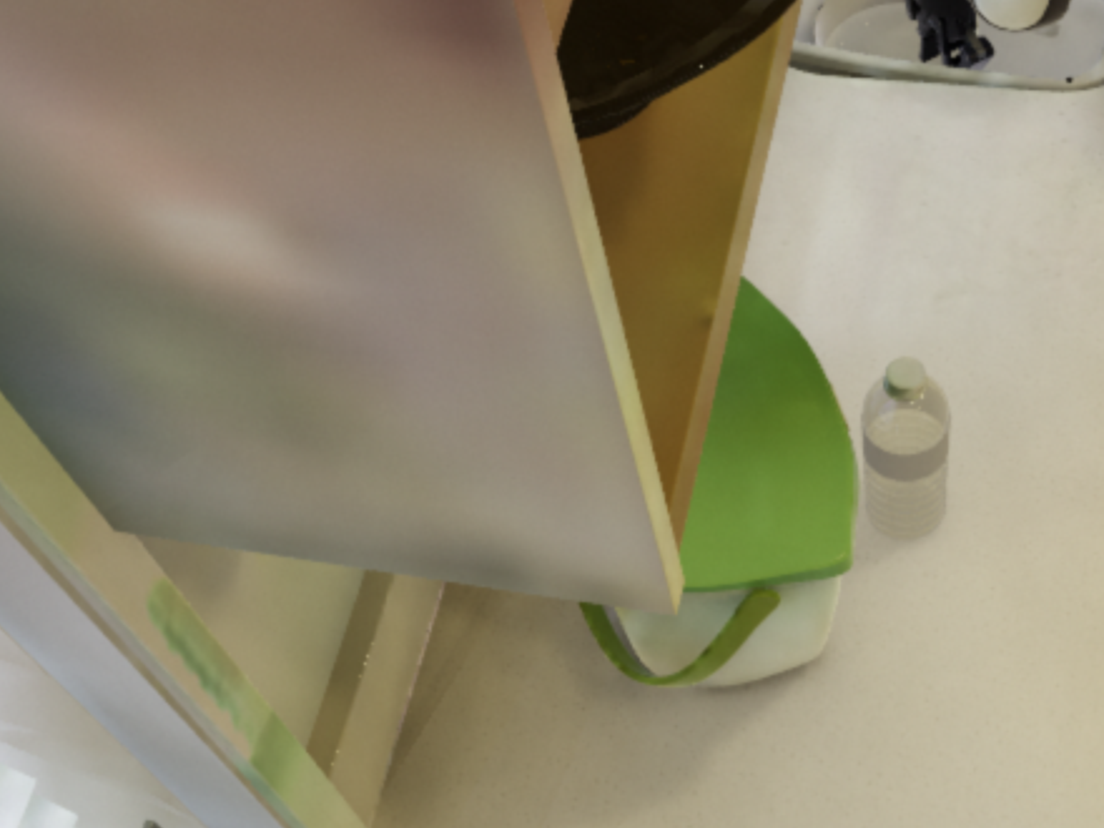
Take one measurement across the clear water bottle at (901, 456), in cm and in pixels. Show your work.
True span ≈ 6.3 cm
Opposite edges: (863, 456), (947, 456)
Span in the image = 947 - 863 = 84 px
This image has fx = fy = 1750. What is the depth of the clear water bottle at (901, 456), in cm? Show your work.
Depth = focal length · true span / span in the image = 1750 · 6.3 / 84 = 131.2 cm
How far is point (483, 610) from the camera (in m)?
1.424
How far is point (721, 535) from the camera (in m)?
1.166
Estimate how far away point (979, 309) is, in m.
1.503
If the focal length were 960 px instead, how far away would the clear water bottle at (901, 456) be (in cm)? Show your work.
Depth = focal length · true span / span in the image = 960 · 6.3 / 84 = 72.0 cm
